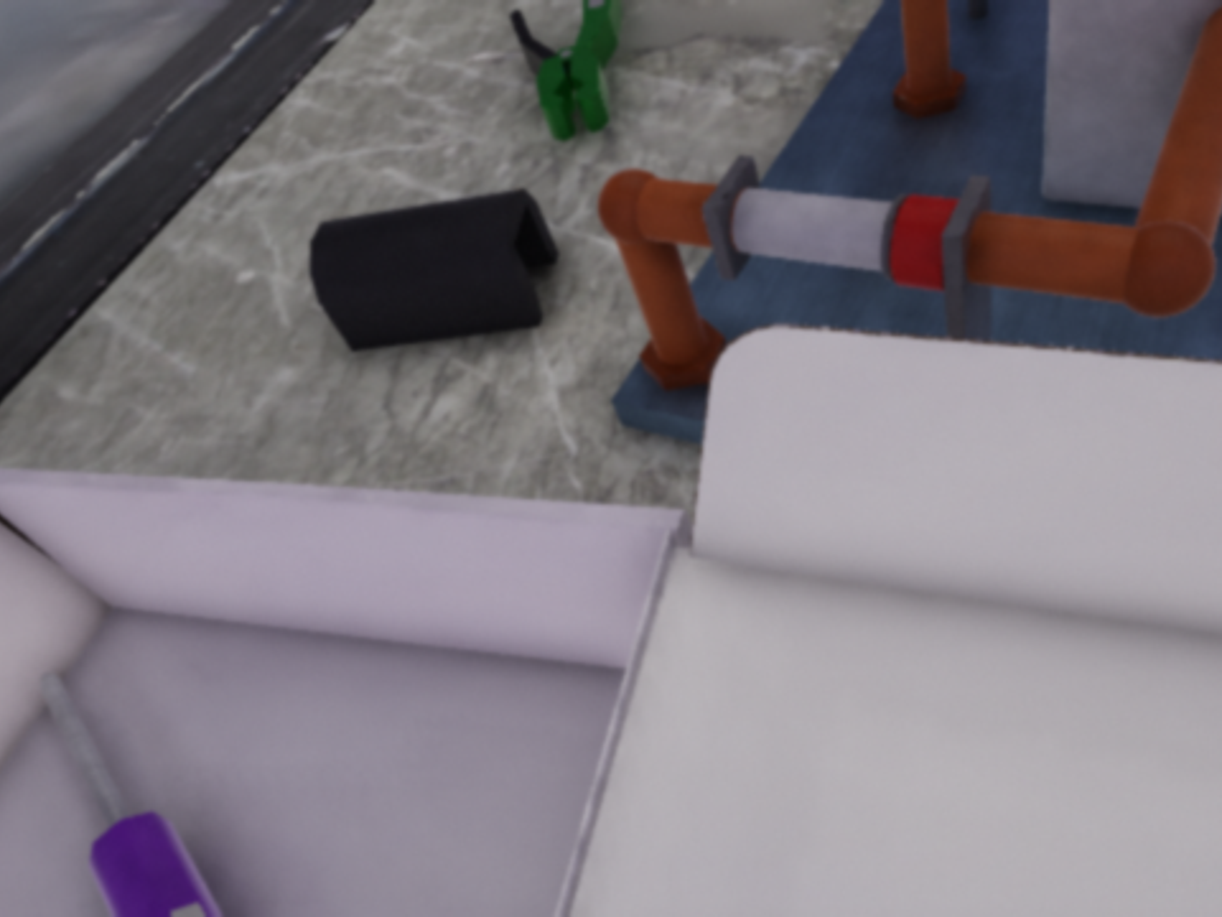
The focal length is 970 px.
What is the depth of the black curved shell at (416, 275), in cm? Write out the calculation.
True size: about 8.8 cm
Endpoints: (315, 292), (559, 253)
Size in the image = sqrt((559 - 315)^2 + (292 - 253)^2) = 247 px
Depth = focal length * true size / size in the image = 970 * 8.8 / 247 = 34.6 cm
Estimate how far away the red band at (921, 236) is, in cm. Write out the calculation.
True size: about 2.0 cm
Endpoints: (913, 287), (929, 196)
Size in the image = sqrt((929 - 913)^2 + (287 - 196)^2) = 92 px
Depth = focal length * true size / size in the image = 970 * 2.0 / 92 = 21.1 cm
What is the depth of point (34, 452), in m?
0.371
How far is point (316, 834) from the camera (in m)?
0.239
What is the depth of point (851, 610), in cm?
18.6
